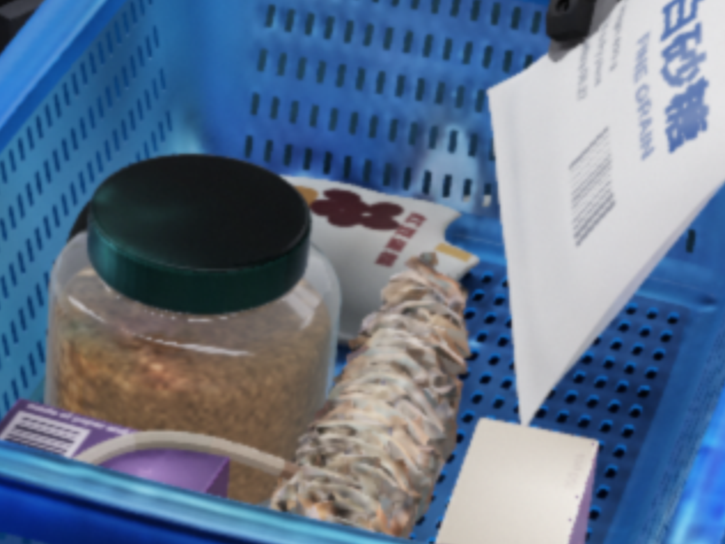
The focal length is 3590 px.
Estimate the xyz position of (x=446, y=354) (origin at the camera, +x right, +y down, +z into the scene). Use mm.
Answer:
(27, 26, 1145)

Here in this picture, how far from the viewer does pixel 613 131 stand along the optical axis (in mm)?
1052

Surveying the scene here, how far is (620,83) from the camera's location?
1060 millimetres

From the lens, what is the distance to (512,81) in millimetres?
1153

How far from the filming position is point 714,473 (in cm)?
99.6

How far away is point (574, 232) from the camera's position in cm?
105.0

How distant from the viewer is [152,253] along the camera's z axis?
1.085 meters

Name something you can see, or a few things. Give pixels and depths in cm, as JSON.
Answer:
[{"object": "shaggy beige cylinder", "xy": [402, 428], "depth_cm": 110.6}]

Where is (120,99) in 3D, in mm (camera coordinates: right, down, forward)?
(-81, -58, 1215)

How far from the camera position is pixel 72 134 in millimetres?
1183

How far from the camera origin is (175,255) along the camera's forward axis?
3.558 feet
